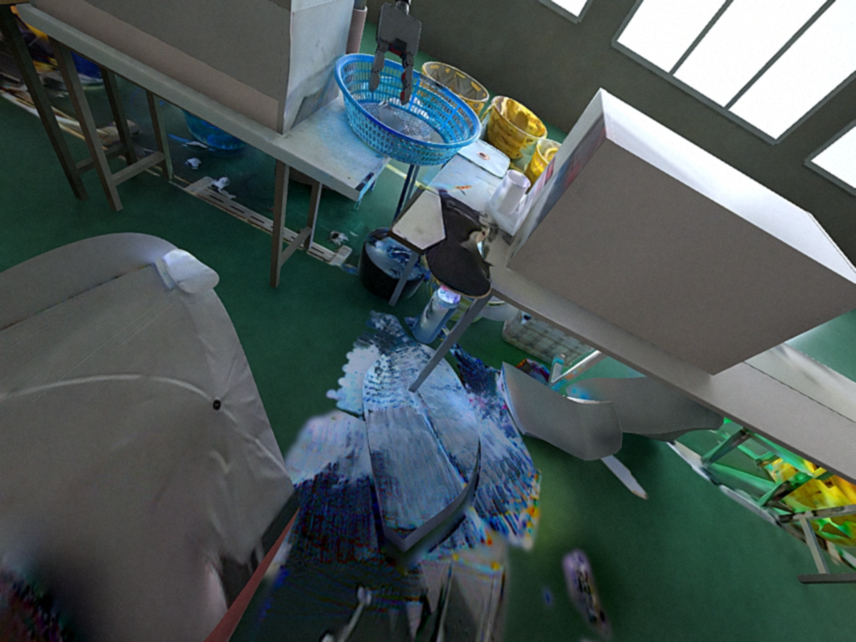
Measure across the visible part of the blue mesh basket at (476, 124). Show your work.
True span ≈ 44.4 cm
Edge pixels: (336, 80), (466, 145)
Apparent span = √((466 − 336)² + (145 − 80)²) = 145 px
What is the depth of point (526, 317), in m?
1.77
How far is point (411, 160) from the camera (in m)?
1.27
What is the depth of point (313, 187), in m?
1.54
